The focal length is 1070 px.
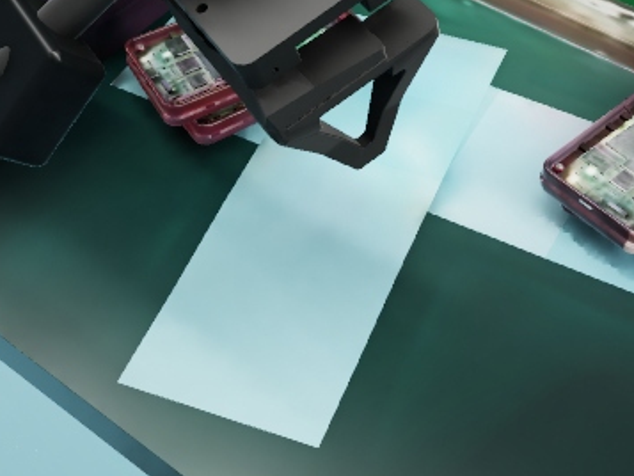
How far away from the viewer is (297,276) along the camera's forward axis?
1.536 feet

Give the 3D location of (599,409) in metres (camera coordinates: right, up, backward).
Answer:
(0.112, -0.068, -0.428)

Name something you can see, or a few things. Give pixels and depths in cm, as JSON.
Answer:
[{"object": "pale blue strip", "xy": [276, 277], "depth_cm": 46.8}]

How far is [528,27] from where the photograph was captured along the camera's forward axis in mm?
568

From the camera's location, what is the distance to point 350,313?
0.46m

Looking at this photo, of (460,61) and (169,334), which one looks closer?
(169,334)

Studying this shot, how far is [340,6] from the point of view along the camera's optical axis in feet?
1.07

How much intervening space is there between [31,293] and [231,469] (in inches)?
4.94

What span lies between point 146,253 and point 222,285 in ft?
0.13

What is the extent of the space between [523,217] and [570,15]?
0.14 meters

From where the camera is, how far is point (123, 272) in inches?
18.72

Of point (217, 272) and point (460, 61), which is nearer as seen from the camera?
point (217, 272)

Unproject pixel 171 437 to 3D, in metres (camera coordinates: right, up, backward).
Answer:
(-0.058, -0.079, -0.425)

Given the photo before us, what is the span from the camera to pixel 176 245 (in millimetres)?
484

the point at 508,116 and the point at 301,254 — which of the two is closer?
the point at 301,254

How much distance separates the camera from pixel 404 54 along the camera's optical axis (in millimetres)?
349

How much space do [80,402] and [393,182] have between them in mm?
172

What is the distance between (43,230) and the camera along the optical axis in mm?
492
